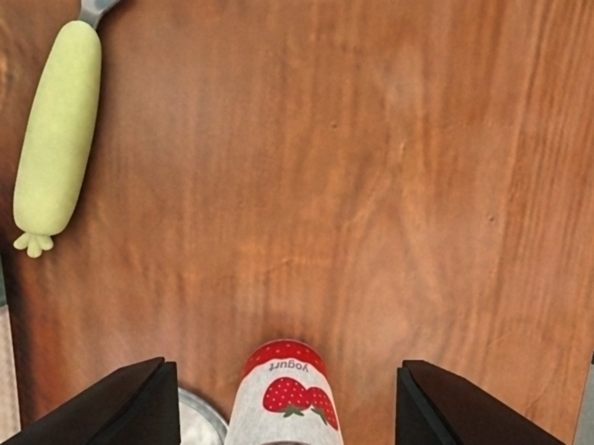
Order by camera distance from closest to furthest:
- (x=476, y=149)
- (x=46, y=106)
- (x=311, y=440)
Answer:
(x=311, y=440)
(x=46, y=106)
(x=476, y=149)

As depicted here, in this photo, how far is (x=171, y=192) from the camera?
0.428ft

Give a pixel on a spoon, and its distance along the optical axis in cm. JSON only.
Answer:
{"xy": [74, 100], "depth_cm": 11.1}

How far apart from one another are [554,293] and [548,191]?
53 millimetres

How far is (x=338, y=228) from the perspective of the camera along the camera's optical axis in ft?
0.445

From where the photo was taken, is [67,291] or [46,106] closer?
[46,106]

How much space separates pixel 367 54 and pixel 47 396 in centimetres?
22.7

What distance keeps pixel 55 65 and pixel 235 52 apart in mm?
69

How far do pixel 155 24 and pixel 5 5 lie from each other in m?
0.062

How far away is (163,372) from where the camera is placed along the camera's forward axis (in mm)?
61

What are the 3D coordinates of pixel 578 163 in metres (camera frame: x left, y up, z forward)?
(-0.137, 0.029, 0.136)

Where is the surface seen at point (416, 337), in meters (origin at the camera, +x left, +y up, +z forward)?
(-0.062, -0.060, 0.144)

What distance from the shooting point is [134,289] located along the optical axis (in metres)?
0.136

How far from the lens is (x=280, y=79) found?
0.126 m

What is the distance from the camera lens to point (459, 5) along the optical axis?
125 millimetres

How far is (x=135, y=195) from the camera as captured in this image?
130 millimetres

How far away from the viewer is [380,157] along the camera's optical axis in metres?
0.132
